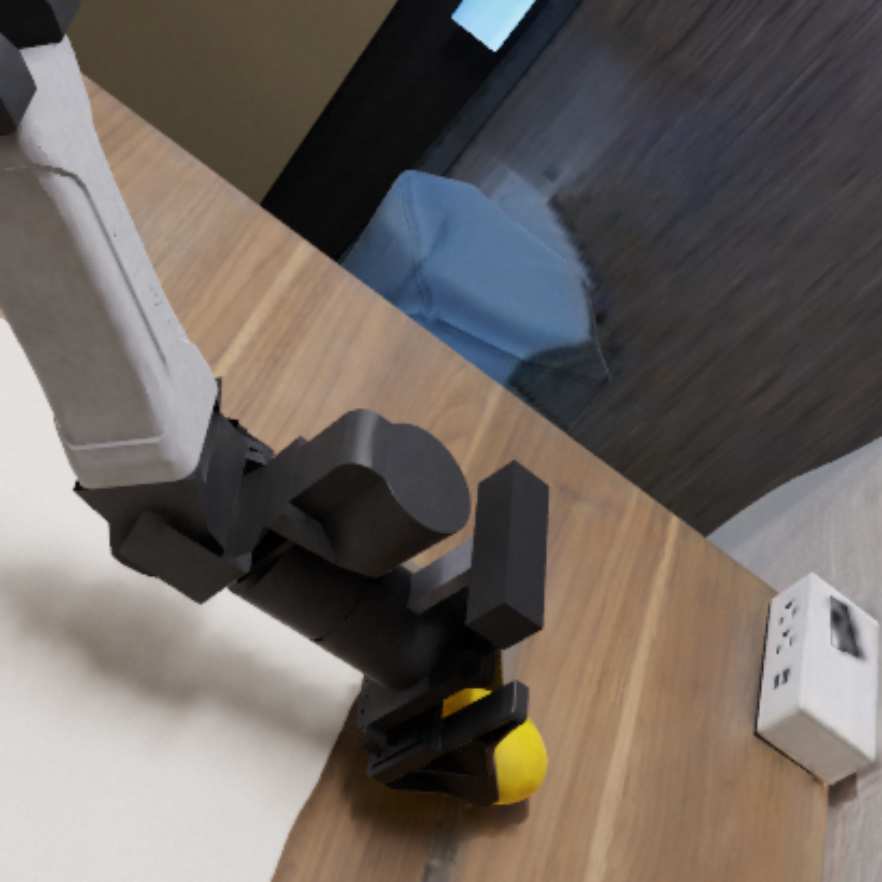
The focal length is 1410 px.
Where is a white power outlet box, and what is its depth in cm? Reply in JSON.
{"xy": [824, 715], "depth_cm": 96.0}
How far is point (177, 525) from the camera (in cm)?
62.9
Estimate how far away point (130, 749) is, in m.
0.701
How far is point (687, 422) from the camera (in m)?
2.491
